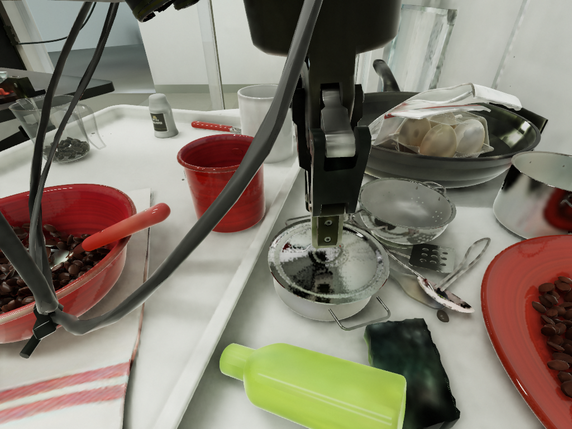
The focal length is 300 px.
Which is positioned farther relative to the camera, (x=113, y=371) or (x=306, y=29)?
(x=113, y=371)

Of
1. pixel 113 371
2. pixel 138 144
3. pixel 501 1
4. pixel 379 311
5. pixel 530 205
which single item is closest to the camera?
pixel 113 371

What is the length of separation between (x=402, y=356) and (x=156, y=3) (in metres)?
0.234

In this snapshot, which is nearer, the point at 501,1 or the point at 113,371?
the point at 113,371

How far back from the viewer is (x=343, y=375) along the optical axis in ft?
0.551

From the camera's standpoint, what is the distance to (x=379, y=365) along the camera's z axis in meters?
0.196

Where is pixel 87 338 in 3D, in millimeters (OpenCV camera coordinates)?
(-146, 92, 220)

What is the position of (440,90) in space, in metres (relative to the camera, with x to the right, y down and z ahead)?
(0.206, -0.165, 0.399)

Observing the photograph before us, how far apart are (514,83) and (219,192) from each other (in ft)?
2.571

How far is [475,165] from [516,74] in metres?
0.538

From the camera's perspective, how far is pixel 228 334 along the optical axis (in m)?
0.232

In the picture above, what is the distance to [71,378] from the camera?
0.632ft

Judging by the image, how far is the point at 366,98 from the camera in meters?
0.585

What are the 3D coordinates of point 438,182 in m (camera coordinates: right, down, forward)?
(0.195, -0.041, 0.383)

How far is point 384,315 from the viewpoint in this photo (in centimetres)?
24.5

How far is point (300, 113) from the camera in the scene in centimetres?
16.3

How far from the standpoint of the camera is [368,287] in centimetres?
21.7

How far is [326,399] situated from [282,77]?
0.151m

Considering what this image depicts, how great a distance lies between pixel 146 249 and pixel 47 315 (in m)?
0.170

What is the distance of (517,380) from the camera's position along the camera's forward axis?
0.588ft

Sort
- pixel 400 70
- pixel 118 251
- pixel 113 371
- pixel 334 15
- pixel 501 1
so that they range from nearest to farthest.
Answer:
pixel 334 15 < pixel 113 371 < pixel 118 251 < pixel 501 1 < pixel 400 70

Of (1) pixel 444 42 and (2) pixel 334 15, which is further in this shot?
(1) pixel 444 42

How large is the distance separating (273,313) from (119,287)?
5.33 inches
